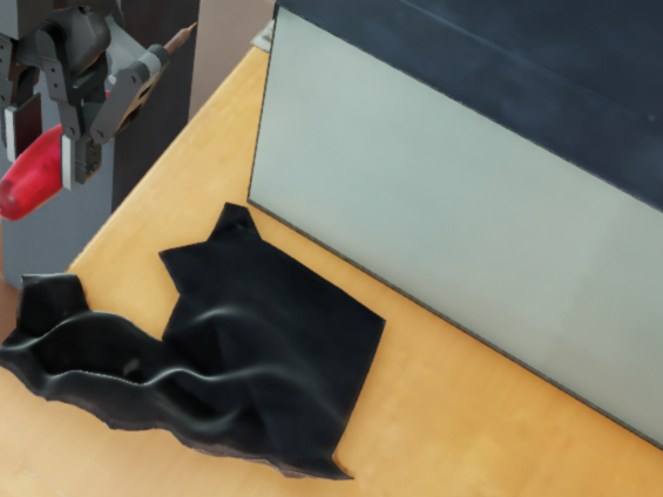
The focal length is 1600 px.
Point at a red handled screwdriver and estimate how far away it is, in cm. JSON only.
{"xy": [17, 184], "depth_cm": 82.9}
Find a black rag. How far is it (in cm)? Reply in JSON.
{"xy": [254, 360], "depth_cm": 87.3}
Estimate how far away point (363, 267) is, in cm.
94.6
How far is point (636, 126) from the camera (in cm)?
79.0
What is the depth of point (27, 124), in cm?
85.1
